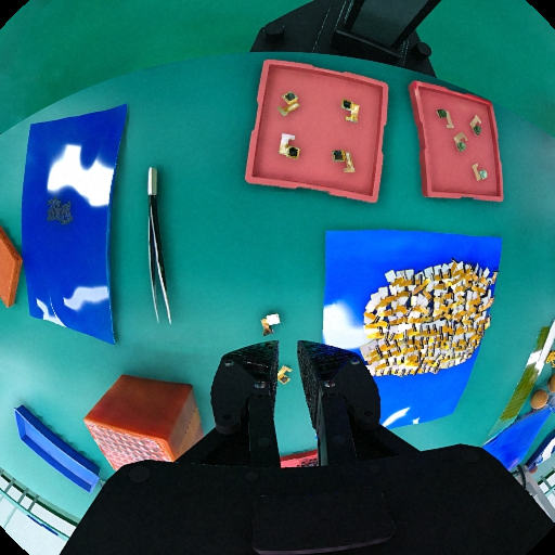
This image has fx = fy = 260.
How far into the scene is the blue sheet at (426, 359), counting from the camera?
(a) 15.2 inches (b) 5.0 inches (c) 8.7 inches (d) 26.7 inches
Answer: (c)
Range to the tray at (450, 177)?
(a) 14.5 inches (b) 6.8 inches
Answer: (b)
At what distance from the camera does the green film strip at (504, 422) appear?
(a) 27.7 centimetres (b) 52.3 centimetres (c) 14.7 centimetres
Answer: (a)
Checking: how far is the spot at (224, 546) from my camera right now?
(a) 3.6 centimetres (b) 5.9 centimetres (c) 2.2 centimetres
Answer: (c)
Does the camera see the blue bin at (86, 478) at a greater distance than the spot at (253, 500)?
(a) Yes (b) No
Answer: (a)
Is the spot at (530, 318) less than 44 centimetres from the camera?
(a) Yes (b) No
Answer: (a)
